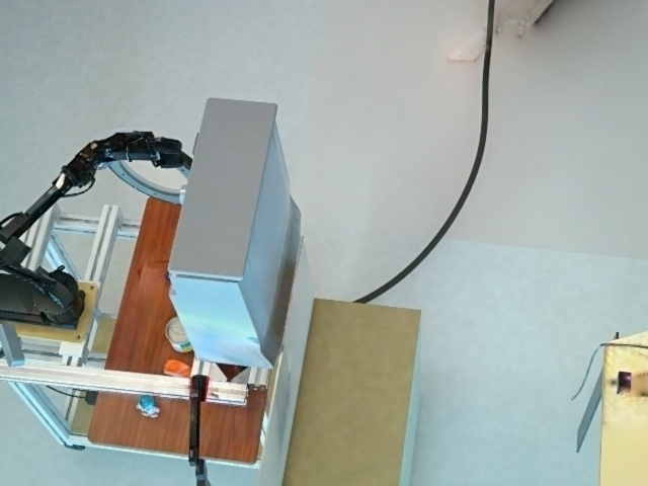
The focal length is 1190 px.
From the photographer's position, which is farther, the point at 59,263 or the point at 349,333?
the point at 59,263

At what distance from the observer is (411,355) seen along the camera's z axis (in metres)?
2.739

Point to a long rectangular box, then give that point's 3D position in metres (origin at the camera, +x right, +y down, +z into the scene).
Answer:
(352, 392), at (0.066, 0.340, 2.707)

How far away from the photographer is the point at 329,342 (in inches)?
108.97

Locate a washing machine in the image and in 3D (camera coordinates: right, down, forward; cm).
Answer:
[241, 192], at (-15.5, -9.4, 223.2)

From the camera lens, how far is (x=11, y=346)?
219.9 centimetres

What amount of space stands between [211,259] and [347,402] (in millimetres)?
674

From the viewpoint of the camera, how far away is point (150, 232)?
2763 millimetres

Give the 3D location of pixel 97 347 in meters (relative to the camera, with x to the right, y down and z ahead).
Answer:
(-0.627, 0.291, 3.298)

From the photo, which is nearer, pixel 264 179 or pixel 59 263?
pixel 264 179

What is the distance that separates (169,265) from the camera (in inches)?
85.45

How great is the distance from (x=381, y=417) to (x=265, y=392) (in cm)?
28.7

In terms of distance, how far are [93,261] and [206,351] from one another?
1.257 feet

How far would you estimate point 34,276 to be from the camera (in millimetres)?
2419

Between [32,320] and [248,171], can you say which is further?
[32,320]

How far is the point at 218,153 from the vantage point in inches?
89.60

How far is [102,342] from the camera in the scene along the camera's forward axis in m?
3.304

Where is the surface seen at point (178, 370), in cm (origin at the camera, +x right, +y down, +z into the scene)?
(-31.4, 27.4, 256.9)

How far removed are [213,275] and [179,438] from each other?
0.524m
